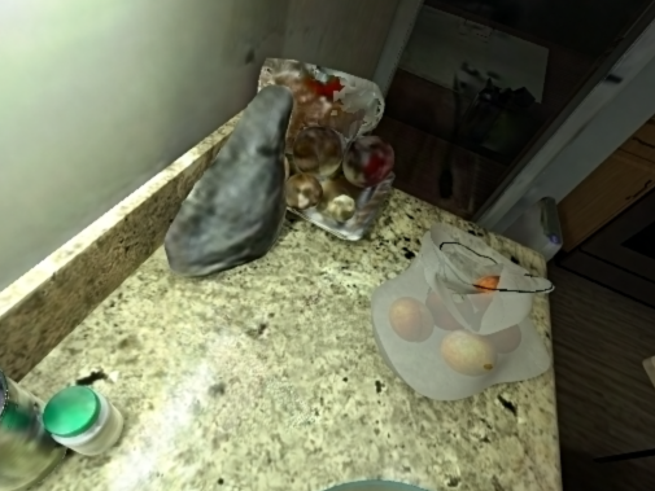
Operator: Do you think the red onion @ (363, 156) or the surface at (40, 296) is closer to the camera?
Robot: The surface at (40, 296).
Operator: Report the depth value at the carrier bag @ (419, 346). Report lengths in centimetres. Round it.
Robot: 44 cm.
Operator: The brown bulb @ (297, 188) — depth? Report lengths in centimetres. Round it.
Robot: 58 cm.
